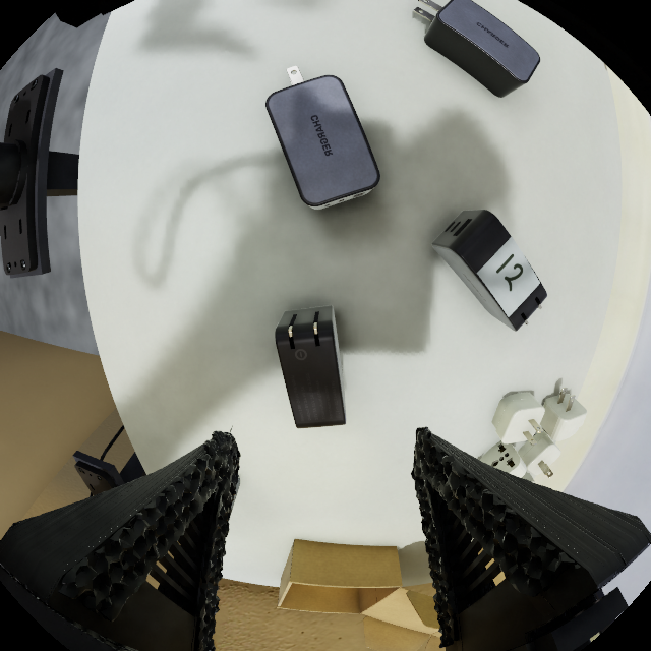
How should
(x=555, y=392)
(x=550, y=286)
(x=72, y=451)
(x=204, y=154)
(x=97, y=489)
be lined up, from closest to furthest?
(x=204, y=154) < (x=550, y=286) < (x=555, y=392) < (x=97, y=489) < (x=72, y=451)

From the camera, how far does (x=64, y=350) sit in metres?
1.026

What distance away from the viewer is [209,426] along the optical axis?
0.214 meters

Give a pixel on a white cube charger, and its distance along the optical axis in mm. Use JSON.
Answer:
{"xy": [527, 415], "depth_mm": 176}

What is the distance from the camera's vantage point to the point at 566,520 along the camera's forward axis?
28 mm

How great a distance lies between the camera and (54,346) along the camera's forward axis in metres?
1.038

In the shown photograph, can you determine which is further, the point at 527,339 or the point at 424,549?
the point at 424,549

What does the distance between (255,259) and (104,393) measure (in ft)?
3.499

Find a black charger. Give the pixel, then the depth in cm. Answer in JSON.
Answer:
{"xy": [463, 35], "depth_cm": 8.5}

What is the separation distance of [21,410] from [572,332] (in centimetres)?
142.8

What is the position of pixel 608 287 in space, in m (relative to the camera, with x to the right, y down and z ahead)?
(0.249, -0.033, 0.160)

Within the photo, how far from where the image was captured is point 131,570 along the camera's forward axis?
0.028 metres

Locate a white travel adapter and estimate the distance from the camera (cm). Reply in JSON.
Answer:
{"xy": [565, 415], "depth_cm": 17.1}

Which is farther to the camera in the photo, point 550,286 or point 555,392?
point 555,392

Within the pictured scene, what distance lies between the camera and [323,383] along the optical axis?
148 mm

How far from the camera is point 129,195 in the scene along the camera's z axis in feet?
0.491

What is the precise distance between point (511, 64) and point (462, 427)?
0.866ft

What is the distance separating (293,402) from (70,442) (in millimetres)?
916

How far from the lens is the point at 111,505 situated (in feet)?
0.118

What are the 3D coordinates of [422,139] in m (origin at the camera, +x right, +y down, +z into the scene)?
(0.057, -0.110, 0.137)
